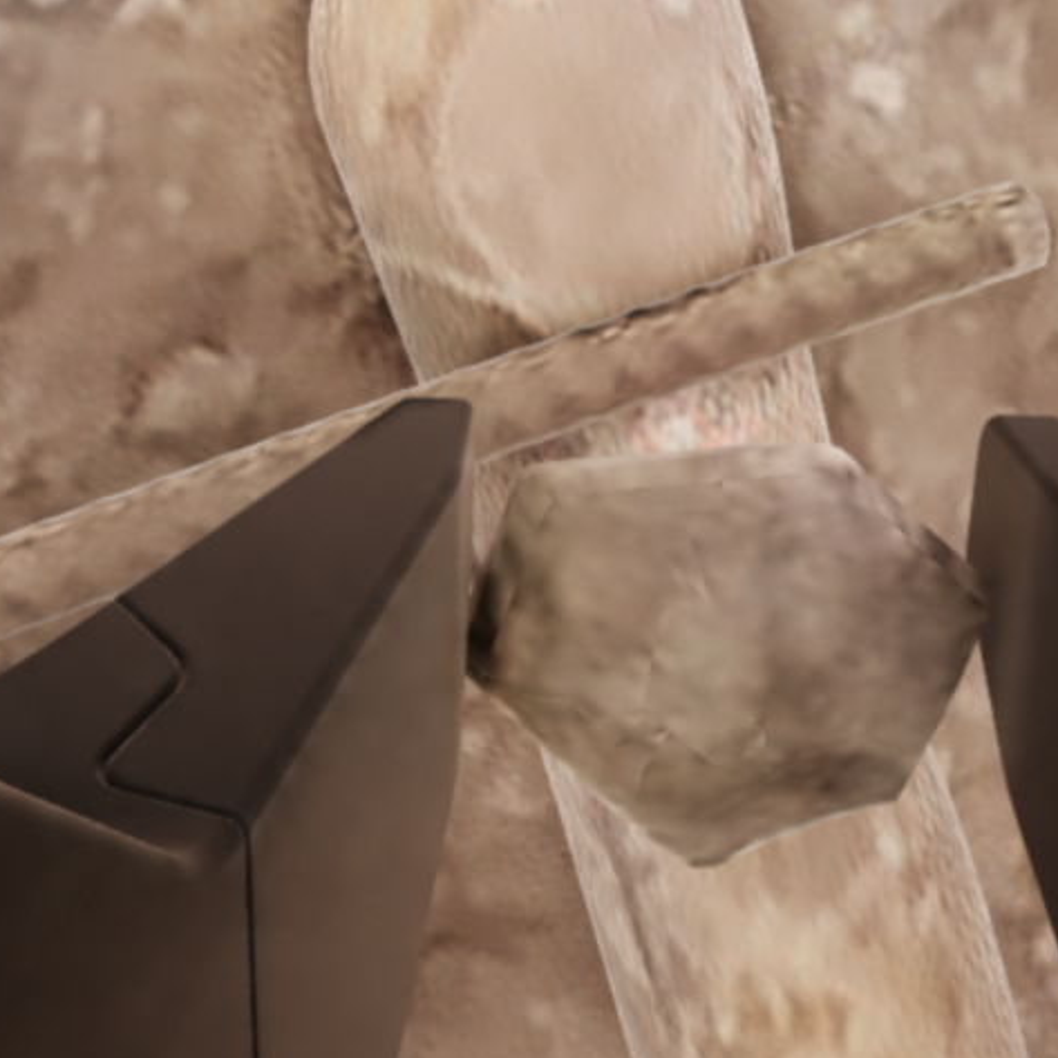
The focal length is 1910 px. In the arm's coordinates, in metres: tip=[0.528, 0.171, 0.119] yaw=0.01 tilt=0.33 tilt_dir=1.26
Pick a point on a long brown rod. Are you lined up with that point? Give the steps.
Long brown rod: pixel (656, 356)
Where the gripper would land: (526, 324)
Gap right in the picture ≈ 0.013 m
Gap up in the picture ≈ -0.003 m
Picture right, in the arm's axes = (cos(yaw), sin(yaw)) = (cos(0.01), sin(0.01)) = (1.000, 0.010)
Picture up, in the arm's axes = (-sin(yaw), cos(yaw)) = (-0.010, 1.000)
Move = gap right × picture right + gap up × picture up = 0.013 × (1.000, 0.010) + (-0.003) × (-0.010, 1.000) = (0.013, -0.003) m
Goal = tip + move = (0.528, 0.171) + (0.013, -0.003) = (0.541, 0.168) m
Length of the move = √(0.013² + (-0.003)²) = 0.013 m
Lined up (within 0.02 m)? 0.013 < 0.02, so yes
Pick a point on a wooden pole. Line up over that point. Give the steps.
Wooden pole: pixel (596, 48)
Where the gripper would land: (526, 324)
Gap right in the picture ≈ 0.006 m
Gap up in the picture ≈ 0.030 m
Picture right, in the arm's axes = (cos(yaw), sin(yaw)) = (cos(0.01), sin(0.01)) = (1.000, 0.010)
Picture up, in the arm's axes = (-sin(yaw), cos(yaw)) = (-0.010, 1.000)
Move = gap right × picture right + gap up × picture up = 0.006 × (1.000, 0.010) + 0.030 × (-0.010, 1.000) = (0.006, 0.030) m
Goal = tip + move = (0.528, 0.171) + (0.006, 0.030) = (0.534, 0.201) m
Length of the move = √(0.006² + 0.030²) = 0.031 m
Lined up already (within 0.02 m)? 0.031 ≥ 0.02, so no
